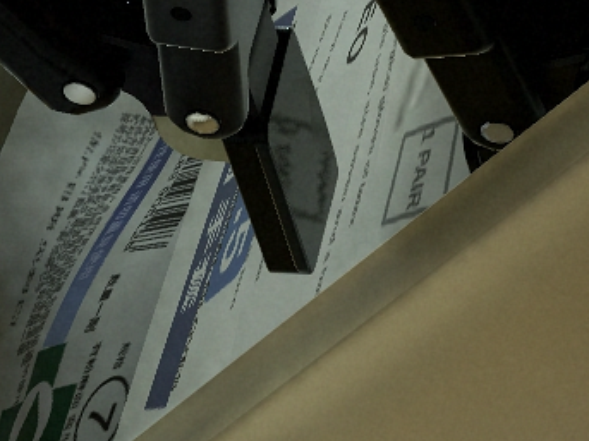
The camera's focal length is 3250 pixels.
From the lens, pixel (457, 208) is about 425 millimetres away.
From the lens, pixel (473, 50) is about 444 millimetres away.
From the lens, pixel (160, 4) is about 449 millimetres away.
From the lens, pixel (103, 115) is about 722 millimetres away.
